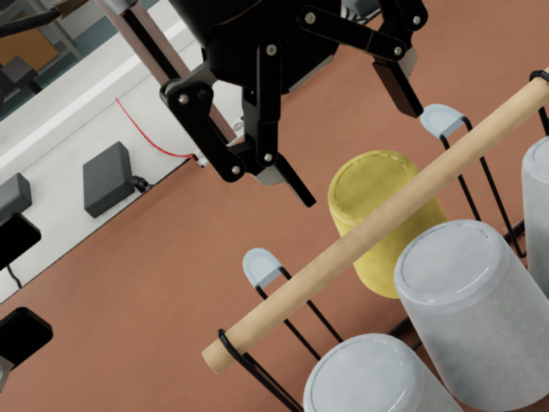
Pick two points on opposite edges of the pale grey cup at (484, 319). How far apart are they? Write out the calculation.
True span ≈ 10.1 cm
Opposite edges: (435, 225), (529, 404)
Apparent span = √((529 − 435)² + (404 − 225)²) = 202 px
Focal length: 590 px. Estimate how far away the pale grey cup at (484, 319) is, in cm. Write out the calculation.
Distance = focal length × true span / apparent span = 590 × 10.1 / 202 = 29.5 cm
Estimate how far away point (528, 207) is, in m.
0.317
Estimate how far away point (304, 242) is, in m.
0.602
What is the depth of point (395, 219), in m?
0.312
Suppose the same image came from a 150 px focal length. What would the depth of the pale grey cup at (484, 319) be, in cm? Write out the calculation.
Distance = focal length × true span / apparent span = 150 × 10.1 / 202 = 7.5 cm
